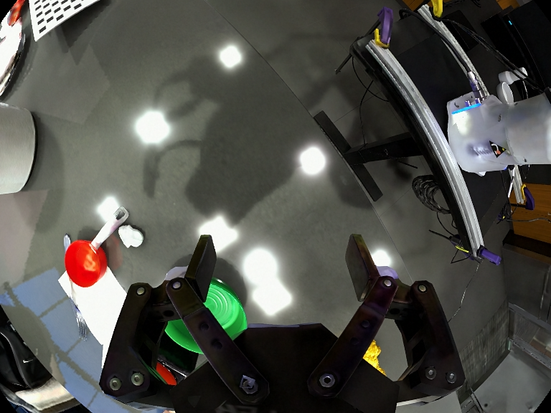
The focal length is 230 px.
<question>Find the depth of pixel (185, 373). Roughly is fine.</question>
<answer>23 centimetres</answer>
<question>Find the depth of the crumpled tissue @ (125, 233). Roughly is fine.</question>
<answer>27 centimetres</answer>
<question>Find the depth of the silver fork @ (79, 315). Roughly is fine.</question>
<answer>29 centimetres</answer>
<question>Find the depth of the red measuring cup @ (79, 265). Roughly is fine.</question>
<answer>26 centimetres</answer>
